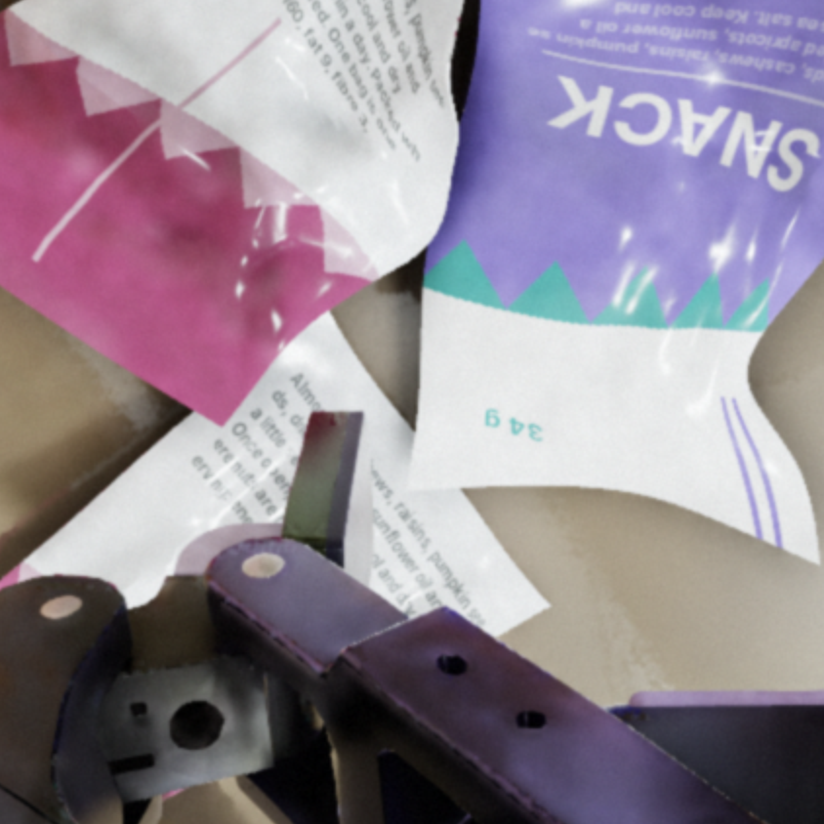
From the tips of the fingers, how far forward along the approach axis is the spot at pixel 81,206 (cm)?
About 1.9 centimeters, forward only.

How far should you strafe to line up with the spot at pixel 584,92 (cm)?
Around 1.1 centimeters to the left.

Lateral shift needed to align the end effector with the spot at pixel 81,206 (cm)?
Roughly 8.6 centimeters to the left for the spot at pixel 81,206.

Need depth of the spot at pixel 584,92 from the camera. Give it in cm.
17.5 centimeters or so.

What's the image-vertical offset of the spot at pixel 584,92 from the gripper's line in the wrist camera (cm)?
4.3 centimeters up relative to the gripper axis.

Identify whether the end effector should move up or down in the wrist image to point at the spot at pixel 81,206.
Go up to aim at the spot at pixel 81,206.

